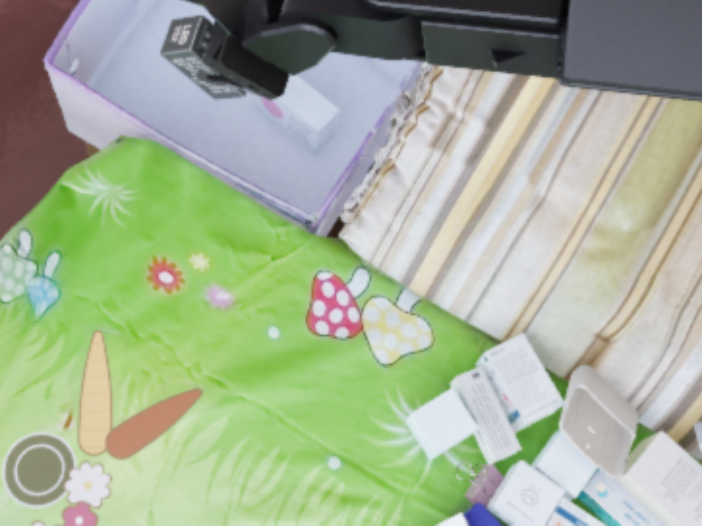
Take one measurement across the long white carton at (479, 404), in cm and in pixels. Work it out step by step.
True size ≈ 7.4 cm
Edge pixels: (464, 373), (505, 457)
Apparent size = sqrt((505 - 464)^2 + (457 - 373)^2) = 93 px
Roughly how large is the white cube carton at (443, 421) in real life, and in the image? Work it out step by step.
True size ≈ 4.7 cm
Edge pixels: (417, 438), (465, 408)
Apparent size = sqrt((465 - 417)^2 + (438 - 408)^2) = 57 px
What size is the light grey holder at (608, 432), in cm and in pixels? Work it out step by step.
True size ≈ 7.0 cm
Edge pixels: (566, 391), (630, 451)
Apparent size = sqrt((630 - 566)^2 + (451 - 391)^2) = 88 px
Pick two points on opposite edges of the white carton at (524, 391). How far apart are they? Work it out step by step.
True size ≈ 6.7 cm
Edge pixels: (498, 346), (540, 419)
Apparent size = sqrt((540 - 498)^2 + (419 - 346)^2) = 84 px
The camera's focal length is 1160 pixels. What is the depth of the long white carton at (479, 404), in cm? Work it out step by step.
Depth = focal length * true size / apparent size = 1160 * 7.4 / 93 = 92.3 cm
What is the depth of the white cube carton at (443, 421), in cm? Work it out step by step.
Depth = focal length * true size / apparent size = 1160 * 4.7 / 57 = 95.6 cm
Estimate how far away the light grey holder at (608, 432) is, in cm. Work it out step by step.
Depth = focal length * true size / apparent size = 1160 * 7.0 / 88 = 92.3 cm
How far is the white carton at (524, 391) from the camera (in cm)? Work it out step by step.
Depth = focal length * true size / apparent size = 1160 * 6.7 / 84 = 92.5 cm
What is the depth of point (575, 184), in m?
0.962
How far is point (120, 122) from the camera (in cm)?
110.6
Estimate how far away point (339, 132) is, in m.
1.231
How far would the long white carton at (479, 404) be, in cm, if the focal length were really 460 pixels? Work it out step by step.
Depth = focal length * true size / apparent size = 460 * 7.4 / 93 = 36.6 cm
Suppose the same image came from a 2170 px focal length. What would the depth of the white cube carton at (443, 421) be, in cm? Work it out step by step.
Depth = focal length * true size / apparent size = 2170 * 4.7 / 57 = 178.9 cm
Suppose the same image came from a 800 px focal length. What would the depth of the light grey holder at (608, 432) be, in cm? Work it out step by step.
Depth = focal length * true size / apparent size = 800 * 7.0 / 88 = 63.6 cm
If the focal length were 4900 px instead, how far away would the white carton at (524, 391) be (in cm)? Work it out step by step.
Depth = focal length * true size / apparent size = 4900 * 6.7 / 84 = 390.8 cm
